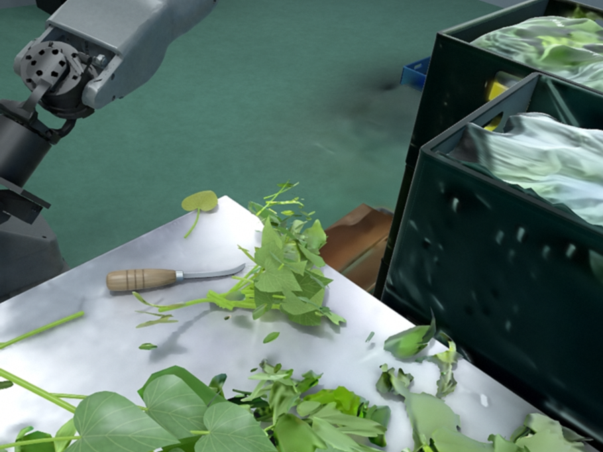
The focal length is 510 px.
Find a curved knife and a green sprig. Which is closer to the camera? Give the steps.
Curved knife: pixel (160, 279), depth: about 69.2 cm
Green sprig: pixel (170, 403), depth: about 42.3 cm
Depths: 42.3 < 69.2
Answer: green sprig
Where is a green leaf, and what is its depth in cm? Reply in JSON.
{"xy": [415, 335], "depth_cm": 68.7}
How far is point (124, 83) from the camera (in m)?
0.587
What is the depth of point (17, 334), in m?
0.617
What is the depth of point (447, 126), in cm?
104.1
